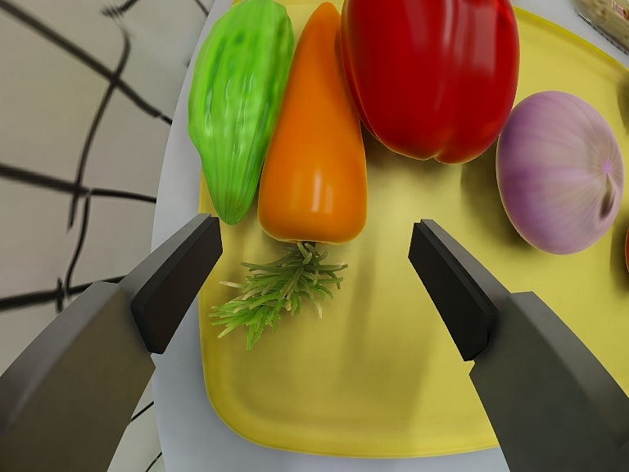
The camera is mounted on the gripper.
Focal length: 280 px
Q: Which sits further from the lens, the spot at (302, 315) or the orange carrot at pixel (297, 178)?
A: The spot at (302, 315)
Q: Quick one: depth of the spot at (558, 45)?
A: 122 millimetres
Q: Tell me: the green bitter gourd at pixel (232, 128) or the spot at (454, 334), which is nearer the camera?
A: The spot at (454, 334)
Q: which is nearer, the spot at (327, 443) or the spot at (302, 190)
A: The spot at (302, 190)
